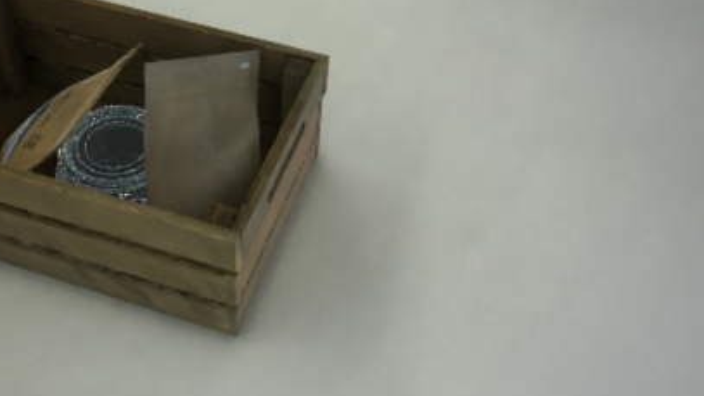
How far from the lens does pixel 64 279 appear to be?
77.5 centimetres

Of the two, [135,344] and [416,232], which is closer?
[135,344]

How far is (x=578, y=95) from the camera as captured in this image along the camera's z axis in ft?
3.235

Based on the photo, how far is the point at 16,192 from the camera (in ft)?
2.279

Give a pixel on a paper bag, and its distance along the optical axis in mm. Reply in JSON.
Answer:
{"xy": [45, 127], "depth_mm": 743}

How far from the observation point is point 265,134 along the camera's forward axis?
0.878m

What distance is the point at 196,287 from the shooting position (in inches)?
28.36

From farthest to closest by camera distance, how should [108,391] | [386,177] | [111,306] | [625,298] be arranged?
[386,177] > [625,298] > [111,306] > [108,391]

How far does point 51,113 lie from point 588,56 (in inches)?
23.46

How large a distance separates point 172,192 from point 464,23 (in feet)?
1.514

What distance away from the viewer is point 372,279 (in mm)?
812

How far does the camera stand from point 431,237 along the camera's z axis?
84.7 centimetres

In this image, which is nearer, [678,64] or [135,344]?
[135,344]

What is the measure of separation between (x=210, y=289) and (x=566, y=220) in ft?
1.174

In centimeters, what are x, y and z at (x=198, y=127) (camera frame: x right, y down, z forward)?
(-12.9, -5.9, 74.4)

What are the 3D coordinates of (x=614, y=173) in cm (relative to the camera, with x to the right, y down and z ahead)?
(26.0, -2.4, 91.7)

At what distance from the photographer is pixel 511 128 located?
3.106ft

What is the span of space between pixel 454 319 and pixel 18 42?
0.507 metres
